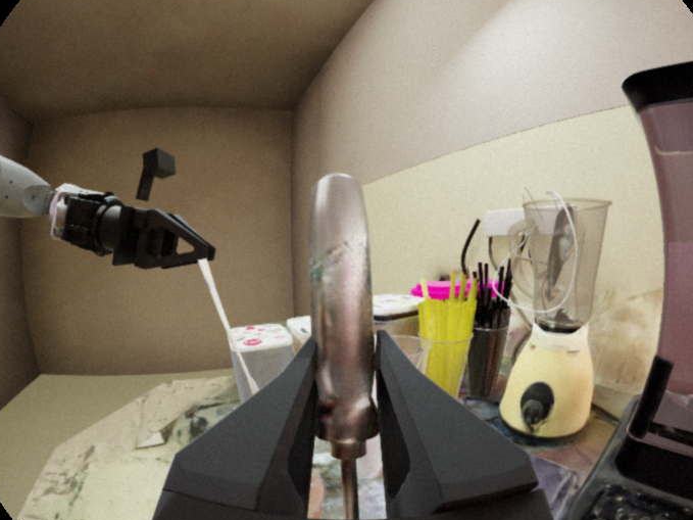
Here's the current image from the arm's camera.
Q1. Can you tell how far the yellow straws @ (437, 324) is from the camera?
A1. Around 44.1cm

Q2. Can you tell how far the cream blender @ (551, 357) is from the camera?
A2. Around 34.6cm

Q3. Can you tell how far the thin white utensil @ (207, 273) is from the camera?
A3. Around 30.1cm

